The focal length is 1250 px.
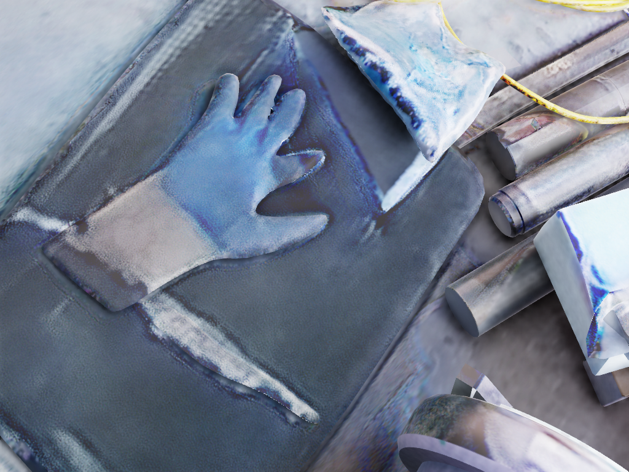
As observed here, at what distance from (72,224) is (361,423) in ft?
0.99

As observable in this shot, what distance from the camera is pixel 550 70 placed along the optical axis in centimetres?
116.8

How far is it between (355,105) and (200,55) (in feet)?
0.49

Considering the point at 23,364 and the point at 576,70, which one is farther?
the point at 576,70

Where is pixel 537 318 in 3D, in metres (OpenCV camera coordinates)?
(0.198, 0.074, 1.117)

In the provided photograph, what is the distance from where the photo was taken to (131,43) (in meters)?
1.15

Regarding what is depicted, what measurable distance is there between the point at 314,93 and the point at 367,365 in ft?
0.83

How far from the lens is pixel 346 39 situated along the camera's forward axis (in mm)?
1118

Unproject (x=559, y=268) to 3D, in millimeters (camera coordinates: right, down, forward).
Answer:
(200, 26, 1021)

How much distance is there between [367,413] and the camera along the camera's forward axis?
1.08m

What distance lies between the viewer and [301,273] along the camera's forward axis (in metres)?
1.09

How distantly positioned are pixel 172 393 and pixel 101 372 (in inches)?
2.47

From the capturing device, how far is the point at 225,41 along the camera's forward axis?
1146 millimetres

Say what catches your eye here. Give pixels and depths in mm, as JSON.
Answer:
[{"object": "blue glove", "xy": [201, 176], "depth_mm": 1101}, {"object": "thick metal bar", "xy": [476, 302], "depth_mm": 1063}, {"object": "plastic bag", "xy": [377, 35], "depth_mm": 1114}, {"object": "steel ring spanner", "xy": [606, 43], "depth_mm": 1183}]

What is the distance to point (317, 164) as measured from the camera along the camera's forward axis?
1120 mm

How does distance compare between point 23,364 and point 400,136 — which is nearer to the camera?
point 23,364

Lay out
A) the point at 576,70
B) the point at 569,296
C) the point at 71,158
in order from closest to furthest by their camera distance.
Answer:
the point at 569,296
the point at 71,158
the point at 576,70

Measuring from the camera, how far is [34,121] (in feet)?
3.70
